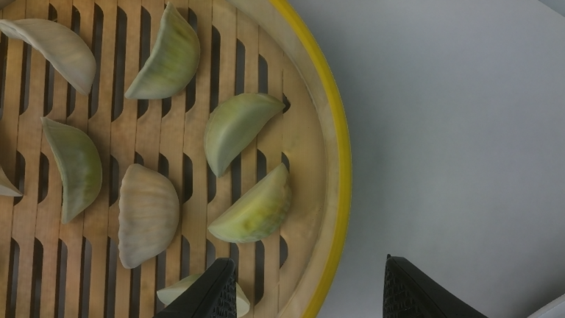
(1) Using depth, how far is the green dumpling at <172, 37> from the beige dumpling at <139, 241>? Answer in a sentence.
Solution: It comes to 4.2 inches.
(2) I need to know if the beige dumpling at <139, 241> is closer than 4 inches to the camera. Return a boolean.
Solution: False
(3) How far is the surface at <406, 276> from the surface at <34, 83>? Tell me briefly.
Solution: About 8.9 inches.
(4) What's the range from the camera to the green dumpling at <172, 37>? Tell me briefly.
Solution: Maybe 7.4 inches.
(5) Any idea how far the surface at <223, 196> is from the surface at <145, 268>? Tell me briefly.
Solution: Close to 2.4 inches.
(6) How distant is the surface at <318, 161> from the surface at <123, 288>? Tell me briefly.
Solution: ~5.2 inches
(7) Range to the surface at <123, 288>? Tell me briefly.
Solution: Depth: 8.0 inches.
